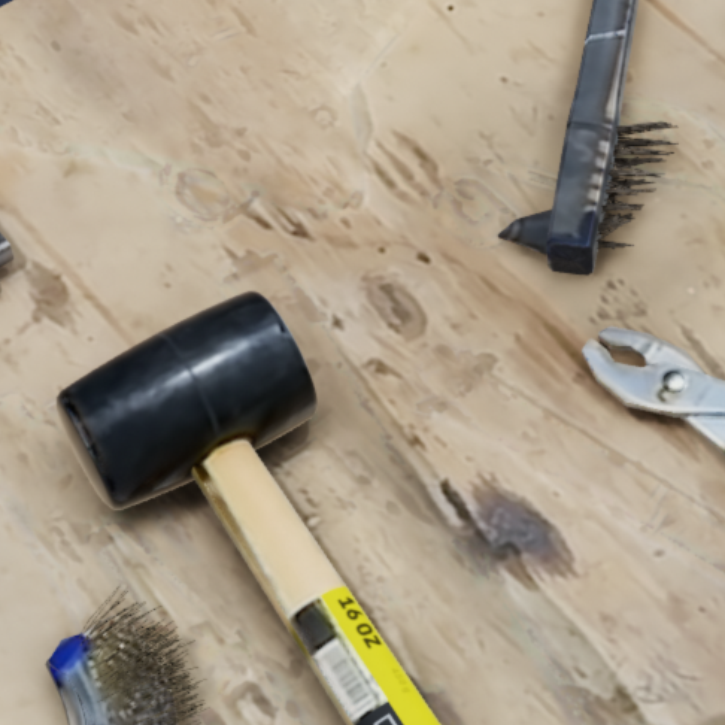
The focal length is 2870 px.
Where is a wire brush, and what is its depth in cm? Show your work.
Location: (114, 680)
Opposite edges: (52, 678), (186, 678)
Apparent size = 186 - 52 = 134 px
Physical size ≈ 5.7 cm
Depth = focal length × physical size / apparent size = 2870 × 5.7 / 134 = 122.1 cm
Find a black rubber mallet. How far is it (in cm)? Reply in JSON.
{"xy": [172, 384], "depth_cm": 118.5}
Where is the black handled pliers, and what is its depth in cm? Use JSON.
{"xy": [679, 382], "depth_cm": 121.2}
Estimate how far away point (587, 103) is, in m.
1.301
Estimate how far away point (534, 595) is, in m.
1.170
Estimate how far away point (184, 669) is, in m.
1.168
